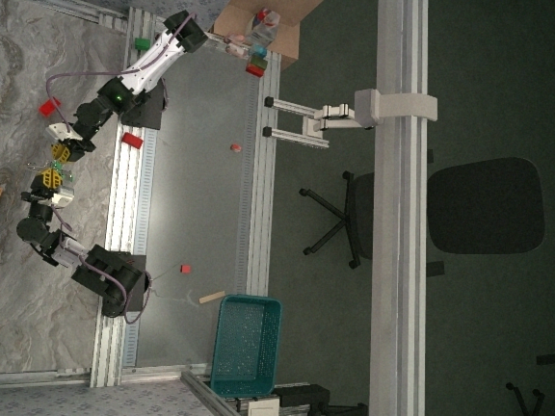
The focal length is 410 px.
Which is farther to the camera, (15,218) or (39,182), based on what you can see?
(15,218)

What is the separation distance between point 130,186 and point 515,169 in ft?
5.600

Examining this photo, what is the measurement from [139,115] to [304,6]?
2.473 ft

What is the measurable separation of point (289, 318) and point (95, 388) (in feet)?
4.605

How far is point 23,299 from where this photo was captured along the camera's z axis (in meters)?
1.148

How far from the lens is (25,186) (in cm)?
117.4

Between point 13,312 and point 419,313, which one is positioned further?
point 13,312

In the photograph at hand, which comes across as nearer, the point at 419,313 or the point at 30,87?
the point at 419,313

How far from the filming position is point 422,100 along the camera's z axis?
21.71 inches

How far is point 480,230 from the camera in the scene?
208.5cm

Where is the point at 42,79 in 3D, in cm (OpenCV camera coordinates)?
(-71.7, -39.3, 122.1)

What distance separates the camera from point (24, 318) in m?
1.145

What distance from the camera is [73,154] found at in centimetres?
106.8

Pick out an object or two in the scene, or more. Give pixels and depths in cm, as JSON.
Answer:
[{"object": "teal basket", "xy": [245, 301], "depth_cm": 147.6}]

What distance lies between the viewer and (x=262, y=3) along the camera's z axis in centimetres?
154.6

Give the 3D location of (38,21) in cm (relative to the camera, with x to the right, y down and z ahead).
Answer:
(-73.6, -57.4, 122.8)

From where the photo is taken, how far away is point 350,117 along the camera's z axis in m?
1.507

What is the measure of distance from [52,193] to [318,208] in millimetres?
1840
